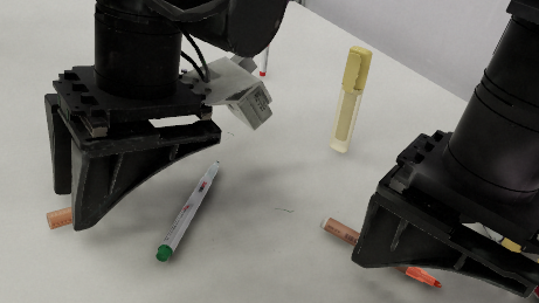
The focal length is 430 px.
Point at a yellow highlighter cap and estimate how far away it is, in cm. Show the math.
Location: (354, 71)
Opposite edges: (351, 92), (362, 46)
Size in pixels = √((362 − 351)² + (92 − 46)²) = 47 px
Real size ≈ 4.6 cm
Distance = focal length × real size / size in pixels = 430 × 4.6 / 47 = 42.1 cm
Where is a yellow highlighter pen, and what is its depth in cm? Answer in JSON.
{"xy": [344, 130], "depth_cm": 46.5}
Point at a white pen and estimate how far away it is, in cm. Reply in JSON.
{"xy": [167, 249], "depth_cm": 31.0}
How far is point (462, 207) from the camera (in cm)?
24.6
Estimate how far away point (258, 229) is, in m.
0.36
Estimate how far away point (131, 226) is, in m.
0.34
